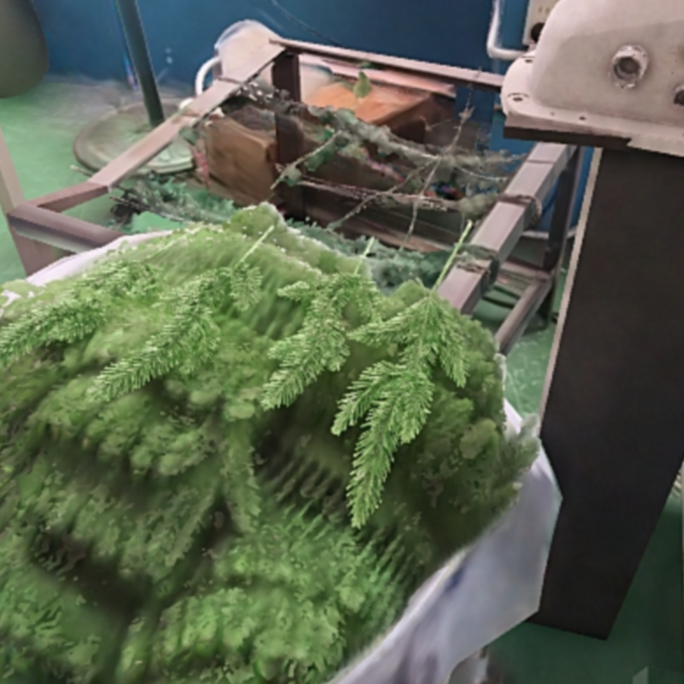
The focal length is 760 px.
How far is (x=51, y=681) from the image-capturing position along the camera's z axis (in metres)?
0.439

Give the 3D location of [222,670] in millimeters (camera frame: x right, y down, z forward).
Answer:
(-69, 190, 428)

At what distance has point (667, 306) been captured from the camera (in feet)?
2.101

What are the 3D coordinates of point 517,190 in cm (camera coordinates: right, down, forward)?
(24.4, -20.7, 107.1)

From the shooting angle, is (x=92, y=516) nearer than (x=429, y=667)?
Yes

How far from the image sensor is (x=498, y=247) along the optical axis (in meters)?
0.991

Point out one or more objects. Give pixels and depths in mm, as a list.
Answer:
- metal frame stand (456, 285): 946 mm
- green pine sprig (407, 405): 535 mm

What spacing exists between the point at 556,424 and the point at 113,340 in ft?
1.444

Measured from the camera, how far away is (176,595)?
47.3cm

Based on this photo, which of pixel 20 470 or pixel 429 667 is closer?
pixel 20 470

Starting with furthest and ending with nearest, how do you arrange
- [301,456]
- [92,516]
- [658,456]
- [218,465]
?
1. [658,456]
2. [301,456]
3. [218,465]
4. [92,516]

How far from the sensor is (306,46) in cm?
143.3

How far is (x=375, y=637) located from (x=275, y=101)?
1.071 meters

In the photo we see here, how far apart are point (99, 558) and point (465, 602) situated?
11.60 inches

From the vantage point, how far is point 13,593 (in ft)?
1.494

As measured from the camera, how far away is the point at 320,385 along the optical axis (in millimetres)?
580

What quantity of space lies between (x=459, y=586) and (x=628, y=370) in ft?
0.851

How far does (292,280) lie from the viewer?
0.660 meters
